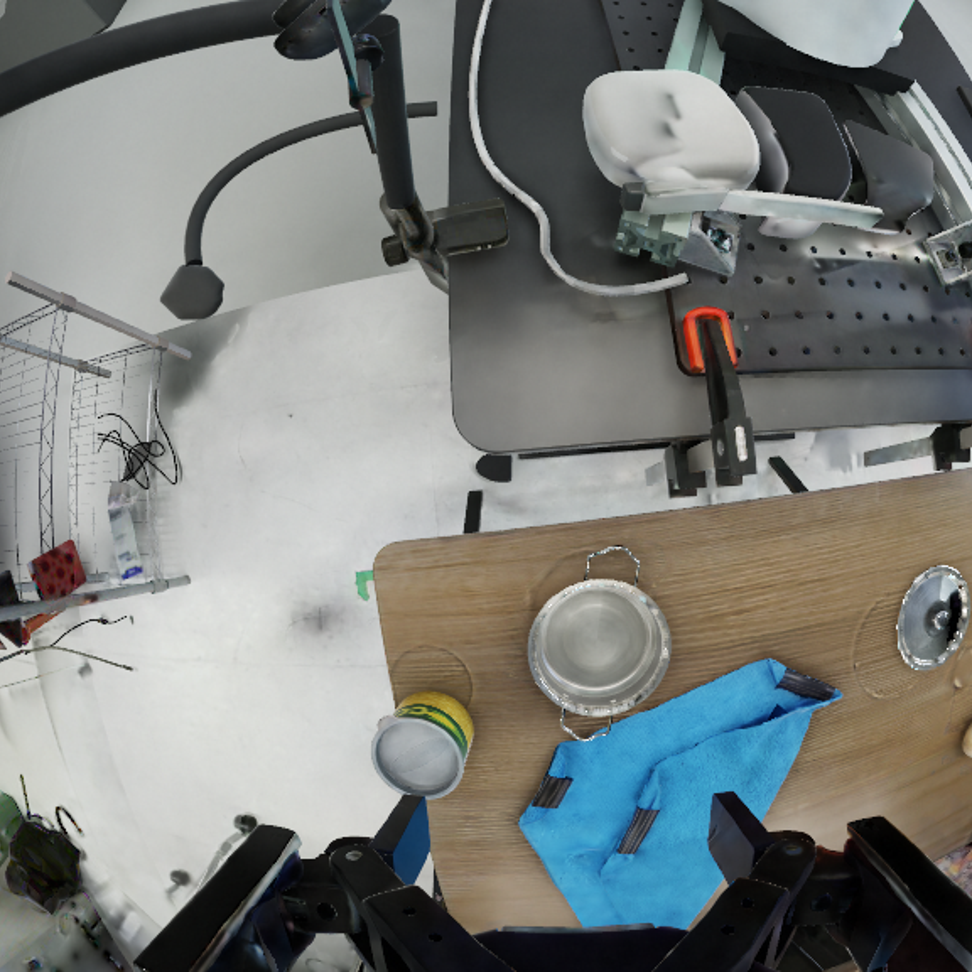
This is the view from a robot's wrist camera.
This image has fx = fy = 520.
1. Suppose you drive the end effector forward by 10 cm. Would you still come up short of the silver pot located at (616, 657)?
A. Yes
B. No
A
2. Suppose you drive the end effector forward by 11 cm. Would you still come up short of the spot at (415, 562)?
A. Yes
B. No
A
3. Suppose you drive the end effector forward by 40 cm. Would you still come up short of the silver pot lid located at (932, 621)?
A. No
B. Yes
A
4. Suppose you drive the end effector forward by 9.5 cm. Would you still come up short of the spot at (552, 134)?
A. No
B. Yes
B
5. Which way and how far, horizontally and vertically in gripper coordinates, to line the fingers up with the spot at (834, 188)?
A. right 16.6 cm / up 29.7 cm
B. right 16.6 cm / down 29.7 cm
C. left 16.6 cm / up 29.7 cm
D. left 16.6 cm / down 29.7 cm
A
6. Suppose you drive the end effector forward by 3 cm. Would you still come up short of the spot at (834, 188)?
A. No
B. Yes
B
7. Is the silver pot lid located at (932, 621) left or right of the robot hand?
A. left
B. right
B
